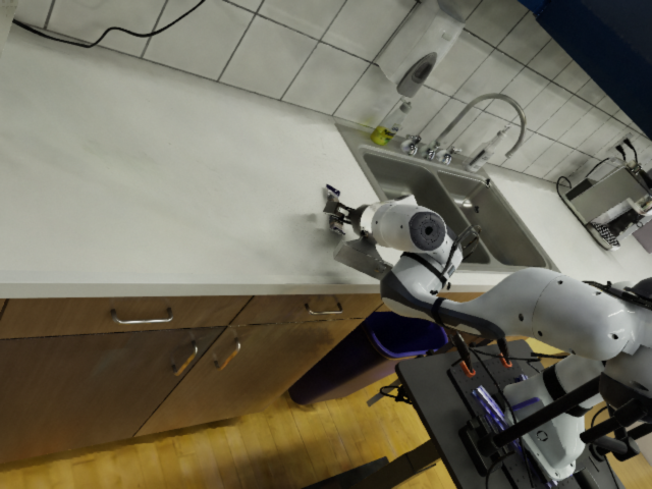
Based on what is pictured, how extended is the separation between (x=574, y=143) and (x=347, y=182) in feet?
4.948

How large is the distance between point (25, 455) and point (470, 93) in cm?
166.3

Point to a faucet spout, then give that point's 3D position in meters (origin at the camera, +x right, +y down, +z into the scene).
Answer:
(482, 98), at (0.502, -0.469, 1.726)

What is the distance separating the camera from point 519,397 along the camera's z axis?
1.200 metres

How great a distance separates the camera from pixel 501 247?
2040 millimetres

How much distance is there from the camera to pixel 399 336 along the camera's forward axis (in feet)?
6.676

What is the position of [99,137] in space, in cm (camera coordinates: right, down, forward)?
(-41.3, -19.6, 98.1)

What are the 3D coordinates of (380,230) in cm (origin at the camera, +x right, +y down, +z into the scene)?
(10.2, -2.6, 100.6)

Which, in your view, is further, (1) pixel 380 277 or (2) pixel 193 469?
(2) pixel 193 469

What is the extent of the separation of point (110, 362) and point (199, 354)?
19.6cm

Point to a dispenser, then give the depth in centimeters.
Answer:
(413,85), 150.6 centimeters

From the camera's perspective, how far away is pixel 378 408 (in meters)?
2.211

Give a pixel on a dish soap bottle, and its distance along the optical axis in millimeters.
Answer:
(394, 124), 1651 millimeters

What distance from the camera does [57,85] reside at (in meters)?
1.006

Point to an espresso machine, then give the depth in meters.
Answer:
(606, 195), 2.424 meters

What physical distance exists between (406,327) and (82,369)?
4.119 feet

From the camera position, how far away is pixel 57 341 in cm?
91.6

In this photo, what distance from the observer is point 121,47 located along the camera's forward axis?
1185 millimetres

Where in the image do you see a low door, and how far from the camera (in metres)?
[218, 386], 1.393 metres

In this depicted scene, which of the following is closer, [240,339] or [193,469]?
[240,339]

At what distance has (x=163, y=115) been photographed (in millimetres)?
1139

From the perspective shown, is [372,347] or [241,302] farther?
[372,347]
